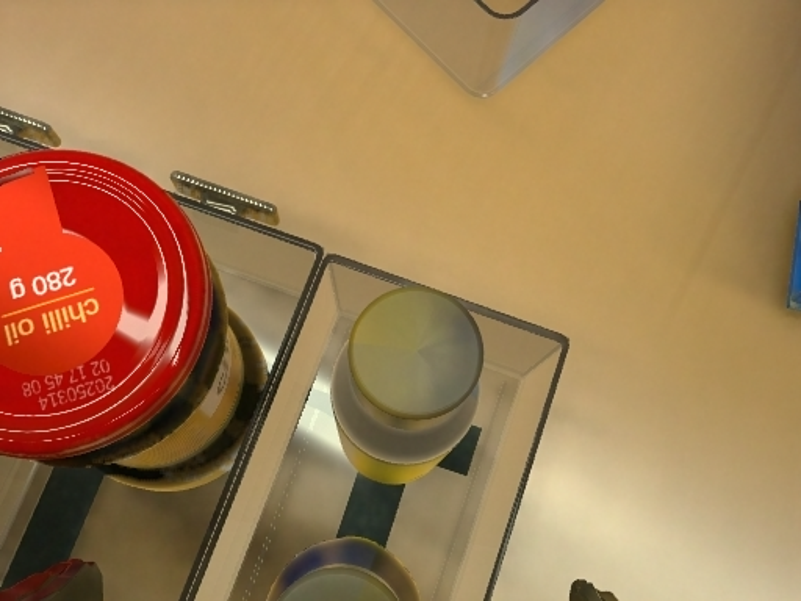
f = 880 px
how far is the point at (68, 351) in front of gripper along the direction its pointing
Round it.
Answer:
5 cm
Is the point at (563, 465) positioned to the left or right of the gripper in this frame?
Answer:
Right
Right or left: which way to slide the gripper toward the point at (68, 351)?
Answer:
Left
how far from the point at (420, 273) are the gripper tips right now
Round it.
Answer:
20 cm
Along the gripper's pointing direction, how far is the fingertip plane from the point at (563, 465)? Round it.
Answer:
13 cm
